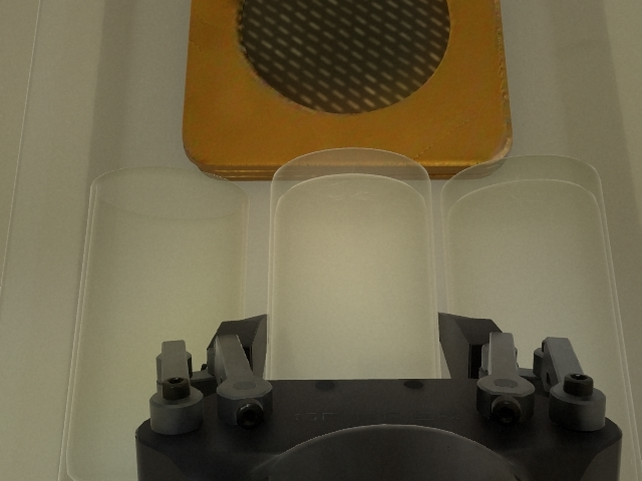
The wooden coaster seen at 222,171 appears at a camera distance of 27.7 centimetres.
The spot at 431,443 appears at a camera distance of 8.7 centimetres.
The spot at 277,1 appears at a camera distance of 29.4 centimetres.
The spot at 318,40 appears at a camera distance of 28.8 centimetres.
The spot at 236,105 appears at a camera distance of 27.7 centimetres.
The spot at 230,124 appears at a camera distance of 27.4 centimetres.
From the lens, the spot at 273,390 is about 13.7 centimetres away.
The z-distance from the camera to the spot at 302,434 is 11.6 centimetres.
